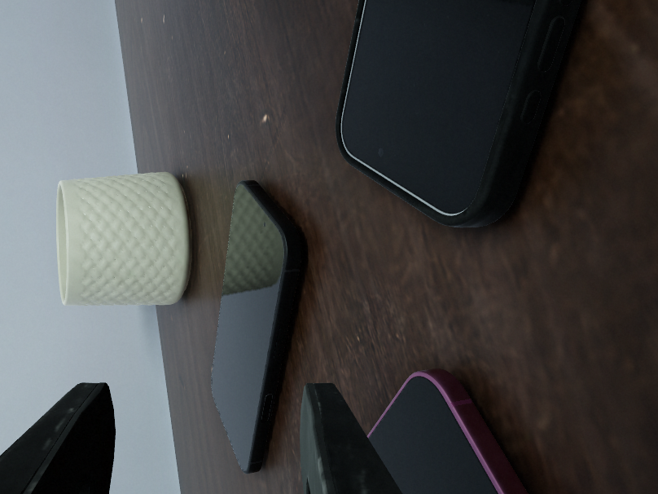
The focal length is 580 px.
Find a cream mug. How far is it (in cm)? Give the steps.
Pixel: (111, 265)
Endpoints: (124, 174), (124, 305)
Size in the image = 305 − 174 = 131 px
Physical size ≈ 9.5 cm
Depth = focal length × physical size / size in the image = 580 × 9.5 / 131 = 42.1 cm
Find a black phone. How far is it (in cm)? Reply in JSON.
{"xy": [255, 294], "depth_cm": 28.1}
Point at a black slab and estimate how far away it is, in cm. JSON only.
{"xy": [497, 183], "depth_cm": 14.0}
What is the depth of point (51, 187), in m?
0.590
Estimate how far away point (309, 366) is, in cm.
25.5
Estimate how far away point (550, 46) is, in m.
0.128
